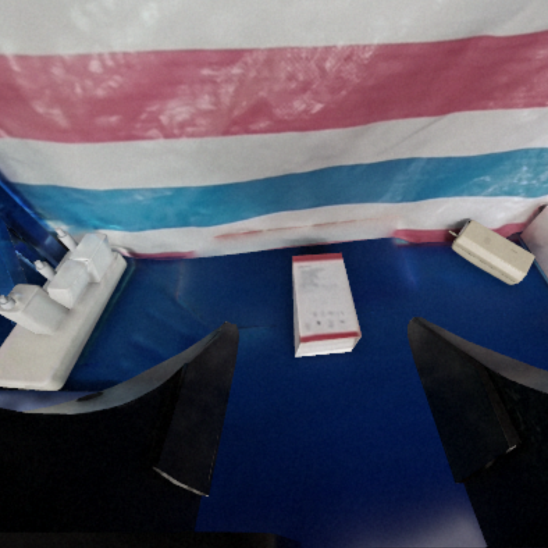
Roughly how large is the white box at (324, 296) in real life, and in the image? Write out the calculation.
True size ≈ 12.9 cm
Edges: (322, 254), (328, 353)
Size in the image = √((328 − 322)² + (353 − 254)²) = 99 px
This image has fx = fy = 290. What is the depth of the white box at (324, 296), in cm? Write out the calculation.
Distance = focal length × true size ÷ size in the image = 290 × 12.9 ÷ 99 = 37.8 cm
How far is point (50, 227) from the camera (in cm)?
41.1
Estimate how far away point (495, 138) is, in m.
0.352
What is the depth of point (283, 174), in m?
0.346
